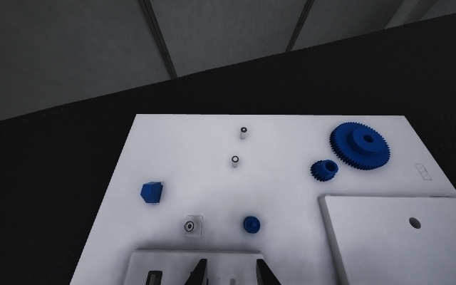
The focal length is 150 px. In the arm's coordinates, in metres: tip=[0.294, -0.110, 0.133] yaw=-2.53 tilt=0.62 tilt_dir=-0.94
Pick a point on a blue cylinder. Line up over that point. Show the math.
Blue cylinder: pixel (249, 226)
Going straight down, the gripper lands at: (231, 253)
Gap right in the image ≈ 0.016 m
Gap up in the image ≈ 0.021 m
Image right, in the arm's axes = (cos(yaw), sin(yaw)) = (cos(-2.53), sin(-2.53)) = (-0.819, -0.574)
Image up, in the arm's axes = (-sin(yaw), cos(yaw)) = (0.574, -0.819)
Move = gap right × image right + gap up × image up = 0.016 × (-0.819, -0.574) + 0.021 × (0.574, -0.819) = (-0.001, -0.026) m
Target = tip + move = (0.294, -0.110) + (-0.001, -0.026) = (0.293, -0.136) m
Distance to move = √((-0.001)² + (-0.026)²) = 0.026 m
Lined up before the move (within 0.02 m)? 0.026 ≥ 0.02, so no
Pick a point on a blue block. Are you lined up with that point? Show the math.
Blue block: pixel (154, 192)
Going straight down, the gripper lands at: (231, 253)
Gap right in the image ≈ -0.075 m
Gap up in the image ≈ 0.050 m
Image right, in the arm's axes = (cos(yaw), sin(yaw)) = (cos(-2.53), sin(-2.53)) = (-0.819, -0.574)
Image up, in the arm's axes = (-sin(yaw), cos(yaw)) = (0.574, -0.819)
Move = gap right × image right + gap up × image up = -0.075 × (-0.819, -0.574) + 0.050 × (0.574, -0.819) = (0.090, 0.002) m
Target = tip + move = (0.294, -0.110) + (0.090, 0.002) = (0.384, -0.108) m
Distance to move = √(0.090² + 0.002²) = 0.090 m
Lined up (within 0.02 m)? 0.090 ≥ 0.02, so no
